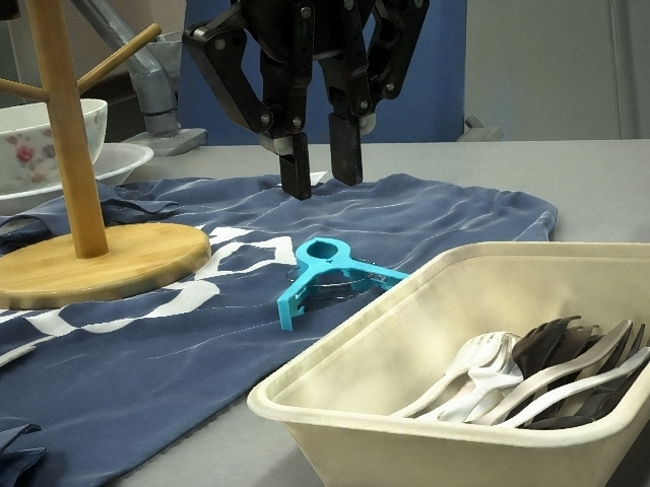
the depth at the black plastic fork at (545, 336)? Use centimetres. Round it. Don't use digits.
Fifty-six centimetres
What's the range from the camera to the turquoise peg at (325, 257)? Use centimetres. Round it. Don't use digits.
Seventy-nine centimetres
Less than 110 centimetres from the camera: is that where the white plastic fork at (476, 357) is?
Yes
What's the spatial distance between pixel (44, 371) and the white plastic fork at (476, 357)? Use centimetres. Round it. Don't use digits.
Twenty-five centimetres
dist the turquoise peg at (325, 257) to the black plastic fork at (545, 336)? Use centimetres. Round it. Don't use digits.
Twenty-five centimetres
